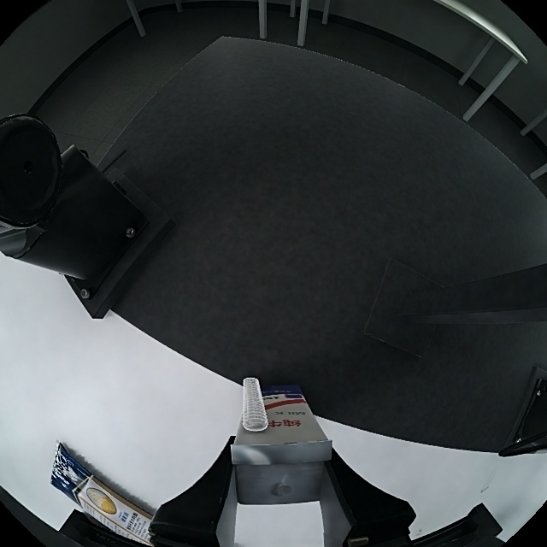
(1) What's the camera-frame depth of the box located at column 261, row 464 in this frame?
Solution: 0.083m
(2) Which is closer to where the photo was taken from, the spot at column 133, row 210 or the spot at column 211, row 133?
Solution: The spot at column 133, row 210
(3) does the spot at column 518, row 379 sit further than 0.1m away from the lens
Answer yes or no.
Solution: Yes
